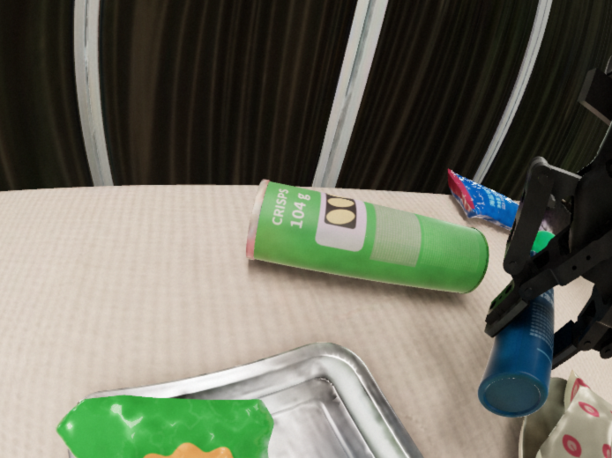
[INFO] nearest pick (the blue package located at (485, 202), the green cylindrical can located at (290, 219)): the green cylindrical can
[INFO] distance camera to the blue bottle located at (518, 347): 10.5 cm
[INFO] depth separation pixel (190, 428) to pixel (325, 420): 6.1 cm
